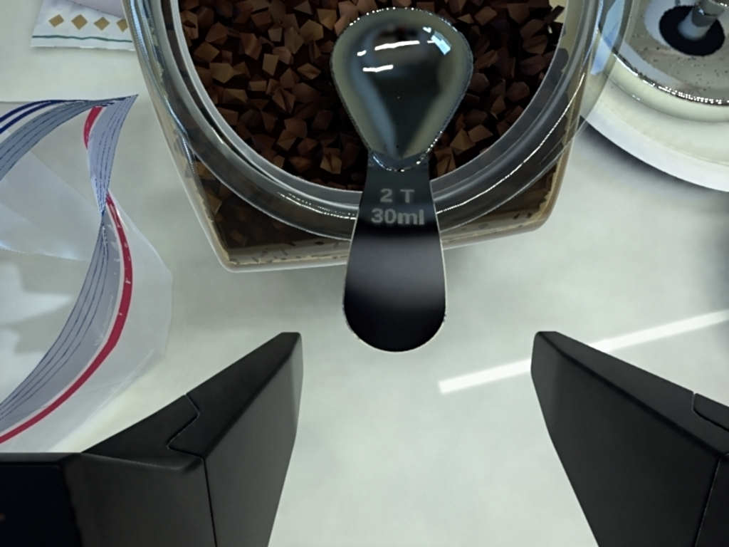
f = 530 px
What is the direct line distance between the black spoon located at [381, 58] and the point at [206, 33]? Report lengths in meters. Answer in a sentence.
A string stretched from the black spoon located at [381, 58] to the point at [206, 33] would measure 0.064 m.

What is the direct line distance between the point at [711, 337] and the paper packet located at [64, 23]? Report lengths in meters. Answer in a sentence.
A string stretched from the point at [711, 337] to the paper packet located at [64, 23] would measure 0.396 m.

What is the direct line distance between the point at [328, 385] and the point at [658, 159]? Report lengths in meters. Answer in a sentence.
A string stretched from the point at [328, 385] to the point at [658, 159] would measure 0.201 m.

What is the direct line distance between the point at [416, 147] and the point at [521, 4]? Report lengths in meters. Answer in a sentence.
A string stretched from the point at [416, 147] to the point at [521, 4] would measure 0.073 m.

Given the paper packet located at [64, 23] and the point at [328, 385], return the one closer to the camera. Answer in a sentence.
Of the paper packet located at [64, 23] and the point at [328, 385], the lower depth value goes to the point at [328, 385].

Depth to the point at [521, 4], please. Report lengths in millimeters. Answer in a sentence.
The point at [521, 4] has a depth from the camera of 194 mm.

